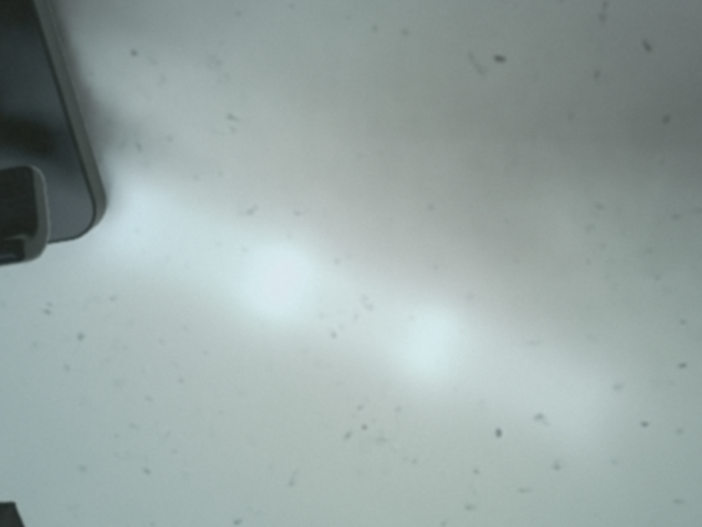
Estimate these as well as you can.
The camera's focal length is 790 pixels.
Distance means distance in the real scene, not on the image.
> How far are the spot at pixel (313, 168) and the spot at pixel (170, 519) from each other?
10.7 centimeters
> farther from camera: the spot at pixel (165, 364) or the spot at pixel (642, 141)?
The spot at pixel (165, 364)
> Let me check the distance from the spot at pixel (447, 464) to the spot at pixel (165, 364).
7.8 centimeters
> Quick sanity check: the spot at pixel (447, 464) more than 48 centimeters out from the camera? (yes/no)
No
> is the spot at pixel (691, 129) nearer to camera compared to the spot at pixel (185, 457)
(yes/no)
Yes
> I wonder if the spot at pixel (170, 519) is further away from the camera than the spot at pixel (313, 168). (yes/no)
Yes
